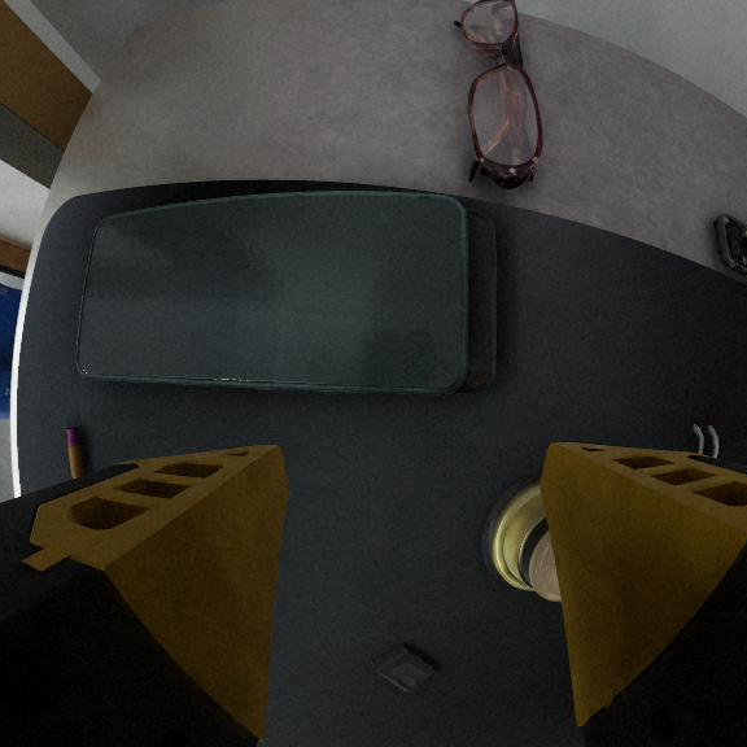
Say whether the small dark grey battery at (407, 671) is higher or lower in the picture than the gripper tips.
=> In the picture, the small dark grey battery at (407, 671) appears lower than the gripper tips.
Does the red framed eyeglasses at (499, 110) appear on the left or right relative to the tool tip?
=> Relative to the gripper, the red framed eyeglasses at (499, 110) is on the right.
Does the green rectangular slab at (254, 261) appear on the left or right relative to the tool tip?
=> Relative to the gripper, the green rectangular slab at (254, 261) is on the left.
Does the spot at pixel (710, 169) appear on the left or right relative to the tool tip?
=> Relative to the gripper, the spot at pixel (710, 169) is on the right.
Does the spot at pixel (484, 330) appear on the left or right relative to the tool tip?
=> Relative to the gripper, the spot at pixel (484, 330) is on the right.
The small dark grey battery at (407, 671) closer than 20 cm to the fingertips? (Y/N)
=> Y
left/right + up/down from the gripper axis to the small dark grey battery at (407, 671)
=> In gripper coordinates, pointing the fingers straight at the small dark grey battery at (407, 671) calls for a shift of 0.1 cm to the right and 13.7 cm down.
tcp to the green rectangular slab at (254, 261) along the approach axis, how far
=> In the pointing direction, the distance still to close between the jaws and the green rectangular slab at (254, 261) is 6.9 cm.
